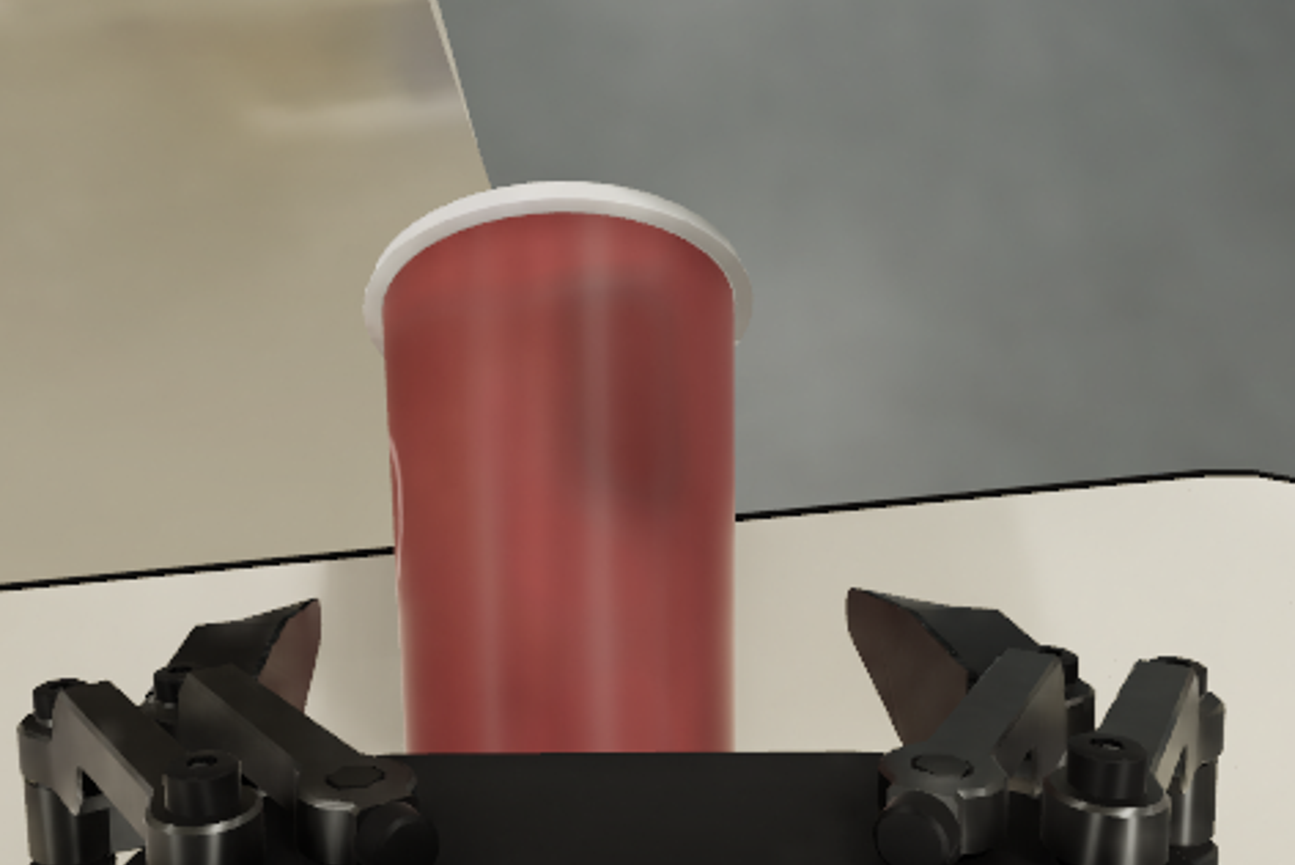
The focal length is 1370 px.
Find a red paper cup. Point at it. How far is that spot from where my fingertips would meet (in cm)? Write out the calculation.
Where the fingertips would meet: at (581, 602), depth: about 23.3 cm
Red paper cup: at (517, 448), depth: about 26.5 cm
Ahead = object depth - fingertip depth = 26.5 - 23.3 = 3.2 cm
Right of the fingertips: about -1.1 cm
Down from the fingertips: about -2.4 cm
Distance = sqrt(ahead^2 + right^2 + down^2) = sqrt(3.2^2 + (-1.1)^2 + (-2.4)^2) = 4.1 cm
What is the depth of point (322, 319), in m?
0.702
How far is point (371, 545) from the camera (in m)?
0.653
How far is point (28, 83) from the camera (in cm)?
61.4
